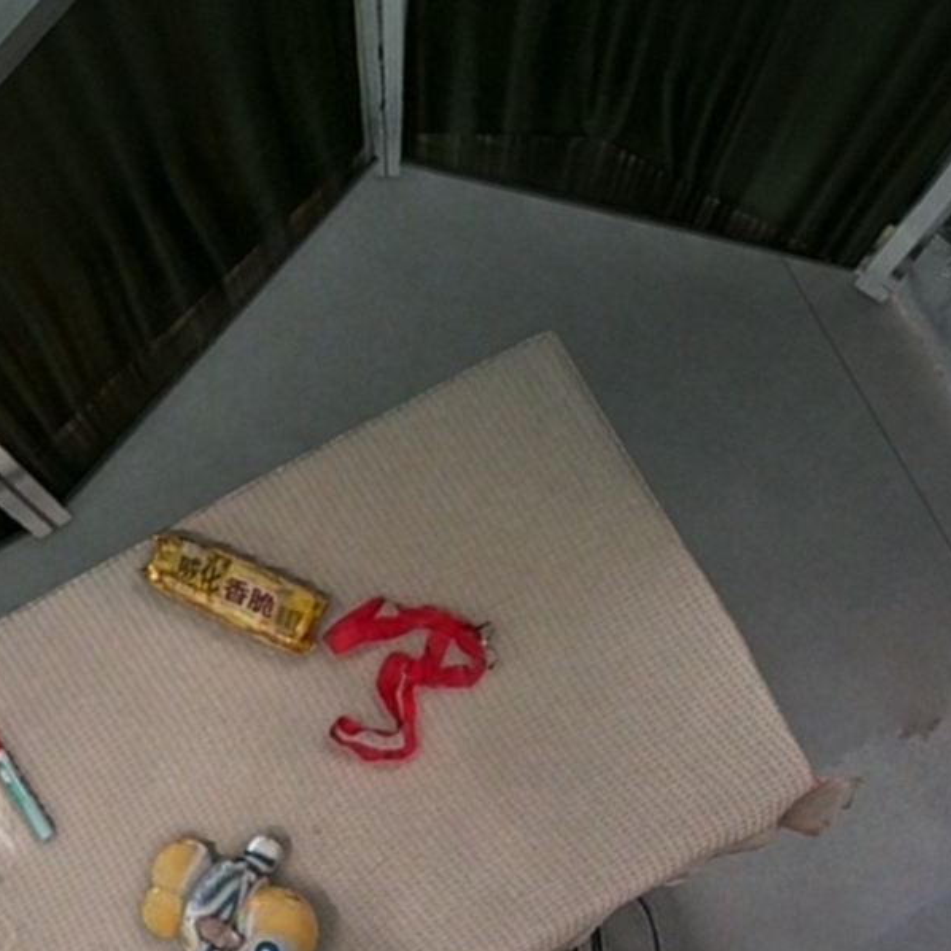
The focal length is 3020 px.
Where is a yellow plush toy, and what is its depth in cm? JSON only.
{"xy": [242, 915], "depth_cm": 325.2}
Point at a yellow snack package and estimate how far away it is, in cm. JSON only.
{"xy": [255, 603], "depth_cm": 333.7}
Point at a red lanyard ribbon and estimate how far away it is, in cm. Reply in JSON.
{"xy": [449, 625], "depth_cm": 334.9}
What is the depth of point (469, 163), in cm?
400.0
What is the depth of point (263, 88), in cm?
322.9
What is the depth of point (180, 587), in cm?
334.1
